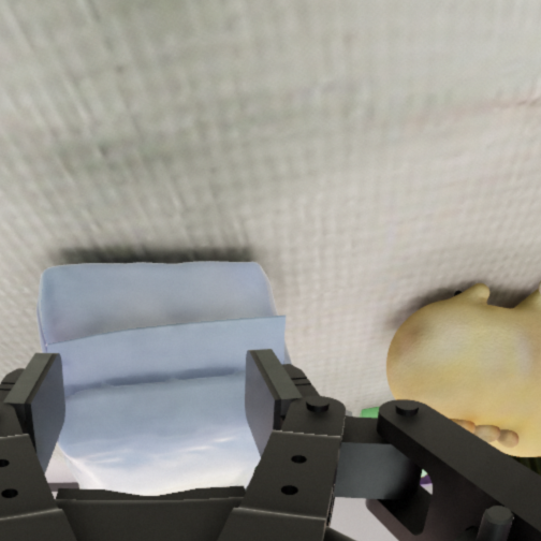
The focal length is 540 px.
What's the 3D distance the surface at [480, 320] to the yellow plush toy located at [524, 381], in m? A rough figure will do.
~0.05 metres
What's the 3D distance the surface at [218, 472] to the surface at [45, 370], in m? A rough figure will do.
~0.13 metres
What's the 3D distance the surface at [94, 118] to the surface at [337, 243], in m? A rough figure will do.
~0.13 metres
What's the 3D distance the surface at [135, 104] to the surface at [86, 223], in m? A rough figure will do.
~0.07 metres
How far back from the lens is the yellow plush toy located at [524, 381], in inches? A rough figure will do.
11 inches or so.
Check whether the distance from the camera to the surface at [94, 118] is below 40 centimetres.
yes
